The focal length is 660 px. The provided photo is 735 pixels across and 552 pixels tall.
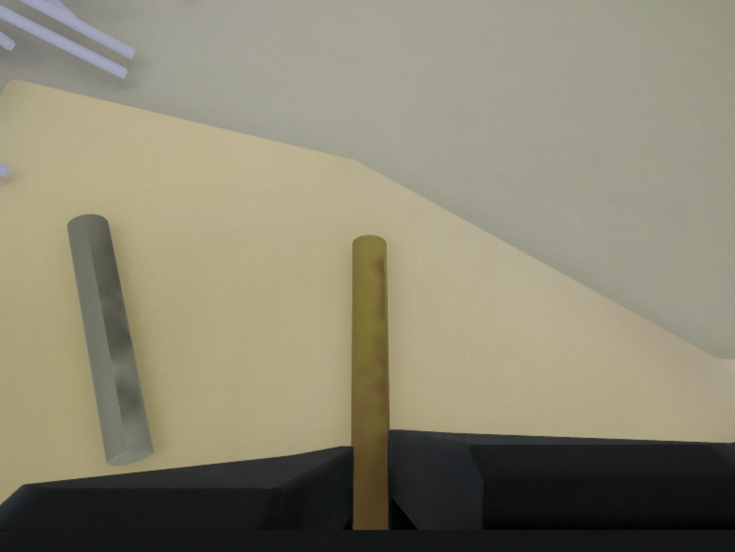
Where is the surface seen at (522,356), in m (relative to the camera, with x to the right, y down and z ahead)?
(0.030, 0.016, 0.129)

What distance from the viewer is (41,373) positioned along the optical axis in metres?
0.13

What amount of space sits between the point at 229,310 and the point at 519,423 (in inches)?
2.38

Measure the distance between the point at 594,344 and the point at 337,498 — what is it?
0.07 meters

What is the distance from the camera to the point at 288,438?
0.402 ft

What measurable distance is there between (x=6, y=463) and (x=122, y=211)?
0.177ft

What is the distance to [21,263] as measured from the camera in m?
0.14

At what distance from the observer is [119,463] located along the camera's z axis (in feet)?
0.38

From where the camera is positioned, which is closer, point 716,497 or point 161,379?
point 716,497

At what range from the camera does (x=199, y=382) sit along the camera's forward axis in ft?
0.42

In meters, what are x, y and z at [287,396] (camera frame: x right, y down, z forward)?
(-0.015, 0.023, 0.126)

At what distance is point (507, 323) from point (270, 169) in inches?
2.41

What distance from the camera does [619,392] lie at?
0.13m

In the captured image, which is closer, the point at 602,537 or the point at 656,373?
the point at 602,537

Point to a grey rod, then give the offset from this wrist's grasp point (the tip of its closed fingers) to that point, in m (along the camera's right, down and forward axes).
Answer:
[91, 264], offset (-0.054, -0.037, 0.012)

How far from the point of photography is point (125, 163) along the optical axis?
147 mm

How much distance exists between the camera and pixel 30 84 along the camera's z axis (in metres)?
0.16

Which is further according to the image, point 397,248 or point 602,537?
point 397,248
